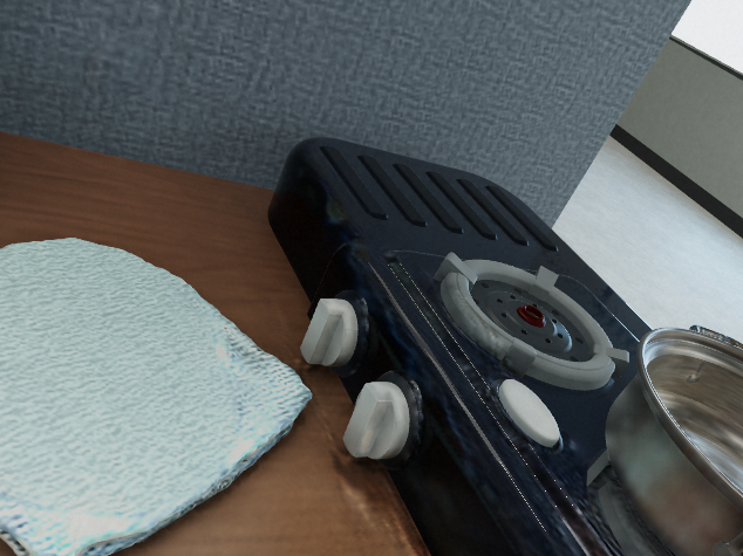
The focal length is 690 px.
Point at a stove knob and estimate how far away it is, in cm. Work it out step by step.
Position in the image: (322, 334)
Edges: (321, 364), (346, 301)
Size in pixels = sqrt((346 - 321)^2 + (364 - 301)^2) = 68 px
True size ≈ 2.8 cm
Distance from the camera = focal length * true size / size in pixels = 690 * 2.8 / 68 = 28.4 cm
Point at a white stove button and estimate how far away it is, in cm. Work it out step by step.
Position in the image: (536, 426)
Edges: (501, 385), (557, 441)
Size in pixels = sqrt((557 - 501)^2 + (441 - 385)^2) = 79 px
True size ≈ 2.7 cm
Distance from the camera = focal length * true size / size in pixels = 690 * 2.7 / 79 = 23.6 cm
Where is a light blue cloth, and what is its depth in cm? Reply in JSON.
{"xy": [60, 443], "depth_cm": 19.8}
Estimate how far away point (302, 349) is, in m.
0.282
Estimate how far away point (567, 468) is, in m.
0.222
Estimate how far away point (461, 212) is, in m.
0.377
